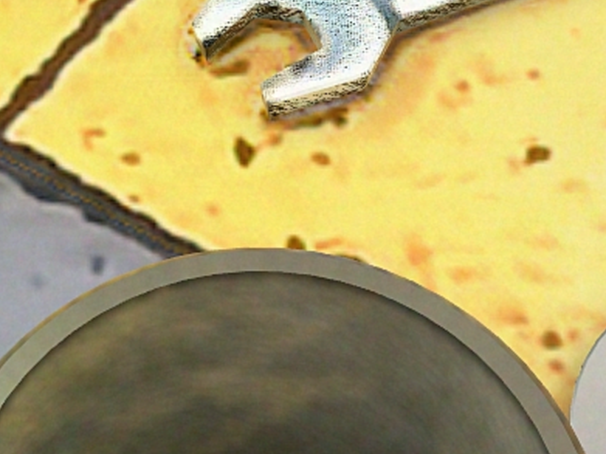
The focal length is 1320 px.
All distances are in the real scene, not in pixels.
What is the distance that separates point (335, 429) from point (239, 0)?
17.2cm

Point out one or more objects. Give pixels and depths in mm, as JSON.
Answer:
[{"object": "metal sleeve", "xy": [112, 417], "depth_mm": 164}]

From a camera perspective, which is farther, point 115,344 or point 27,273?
point 27,273

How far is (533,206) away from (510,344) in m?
0.04

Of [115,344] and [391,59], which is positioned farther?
[391,59]

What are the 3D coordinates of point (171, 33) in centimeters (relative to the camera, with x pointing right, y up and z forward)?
(-3.3, 4.9, 33.1)

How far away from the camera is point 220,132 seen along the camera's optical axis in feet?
1.03

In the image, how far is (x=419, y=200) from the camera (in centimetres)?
30.5

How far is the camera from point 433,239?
29.9 centimetres

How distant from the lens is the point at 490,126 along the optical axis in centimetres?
31.8

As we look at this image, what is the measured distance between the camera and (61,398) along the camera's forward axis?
150 mm

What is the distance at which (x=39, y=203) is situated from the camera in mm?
300

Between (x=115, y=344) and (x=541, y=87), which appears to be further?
(x=541, y=87)

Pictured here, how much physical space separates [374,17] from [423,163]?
0.132 feet

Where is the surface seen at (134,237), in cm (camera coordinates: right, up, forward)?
(-3.8, -0.2, 29.6)

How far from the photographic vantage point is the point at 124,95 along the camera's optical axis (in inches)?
12.56

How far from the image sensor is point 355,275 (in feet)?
0.48

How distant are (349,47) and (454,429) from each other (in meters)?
0.17
